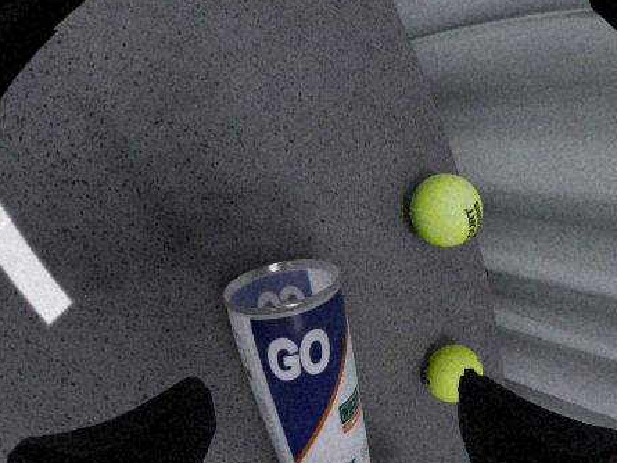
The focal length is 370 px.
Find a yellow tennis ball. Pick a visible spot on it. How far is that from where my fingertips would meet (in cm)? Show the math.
Where the fingertips would meet: pixel (336, 401), depth: about 12.0 cm
Yellow tennis ball: pixel (449, 211), depth: about 29.3 cm
Ahead = object depth - fingertip depth = 29.3 - 12.0 = 17.3 cm
Right of the fingertips: about 8.7 cm
Down from the fingertips: about -9.4 cm
Straight-line distance = sqrt(ahead^2 + right^2 + down^2) = sqrt(17.3^2 + 8.7^2 + (-9.4)^2) = 21.5 cm
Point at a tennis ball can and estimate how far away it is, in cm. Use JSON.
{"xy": [294, 361], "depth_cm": 19.9}
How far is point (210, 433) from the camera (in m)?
0.111
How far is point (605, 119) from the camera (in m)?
0.239
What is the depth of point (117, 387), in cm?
19.4
